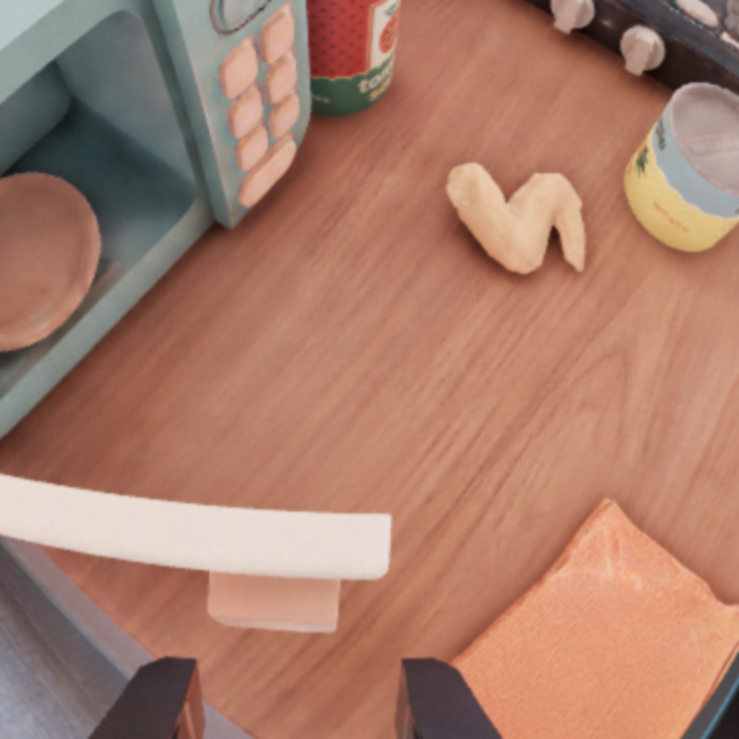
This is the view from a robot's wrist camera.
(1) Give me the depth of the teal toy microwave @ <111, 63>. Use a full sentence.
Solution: The z-distance from the camera to the teal toy microwave @ <111, 63> is 19.3 cm.
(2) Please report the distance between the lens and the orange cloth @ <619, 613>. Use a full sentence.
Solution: The orange cloth @ <619, 613> has a depth from the camera of 23.1 cm.
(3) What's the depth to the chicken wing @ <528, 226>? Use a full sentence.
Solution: From where the picture was taken, the chicken wing @ <528, 226> is about 26.7 cm away.
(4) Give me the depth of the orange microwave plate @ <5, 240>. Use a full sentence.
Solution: The distance from the camera to the orange microwave plate @ <5, 240> is 22.7 cm.
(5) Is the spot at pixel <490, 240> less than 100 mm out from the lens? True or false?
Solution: False
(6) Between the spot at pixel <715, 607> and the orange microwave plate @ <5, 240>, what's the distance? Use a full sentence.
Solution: The real-world distance between the spot at pixel <715, 607> and the orange microwave plate @ <5, 240> is approximately 34.2 cm.
